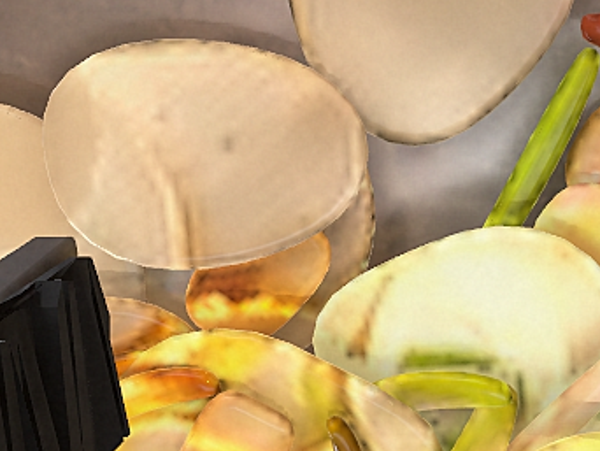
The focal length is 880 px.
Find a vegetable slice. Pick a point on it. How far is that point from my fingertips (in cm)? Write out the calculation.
Where the fingertips would meet: at (383, 336), depth ≈ 8.7 cm
Vegetable slice: at (250, 146), depth ≈ 13.4 cm
Ahead = object depth − fingertip depth = 13.4 − 8.7 = 4.7 cm
Right of the fingertips ≈ -2.1 cm
Down from the fingertips ≈ -2.9 cm
Straight-line distance = √(ahead² + right² + down²) = √(4.7² + (-2.1)² + (-2.9)²) = 5.9 cm
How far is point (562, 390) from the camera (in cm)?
13.7
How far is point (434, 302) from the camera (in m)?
0.140
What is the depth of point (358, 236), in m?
0.145
